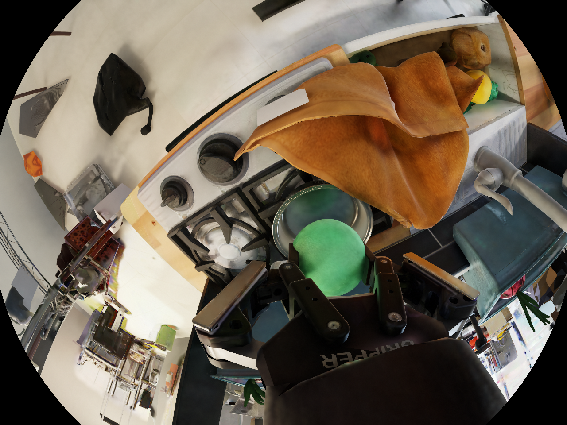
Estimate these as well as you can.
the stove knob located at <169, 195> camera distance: 21 centimetres
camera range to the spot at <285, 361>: 6 centimetres
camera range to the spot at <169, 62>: 57 centimetres
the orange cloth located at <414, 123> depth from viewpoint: 16 centimetres
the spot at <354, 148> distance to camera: 15 centimetres
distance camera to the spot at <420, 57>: 16 centimetres
